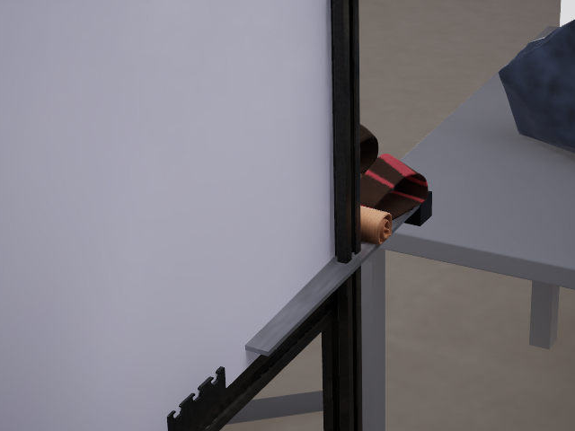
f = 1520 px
Q1. Distance from the point at (155, 126) to the point at (57, 108) (cm)? Leave out the unit.
A1. 13.2

Q2. What is the distance between the camera and the point at (84, 189) (cm)? Leave out the unit.
A2. 112.4

Q3. From this vantage point, how far off is the point at (198, 66) (cm)? Leave out the unit.
A3. 123.3

Q4. What is the distance between the camera and the point at (57, 226) (cm)? Leave out the unit.
A4. 110.2

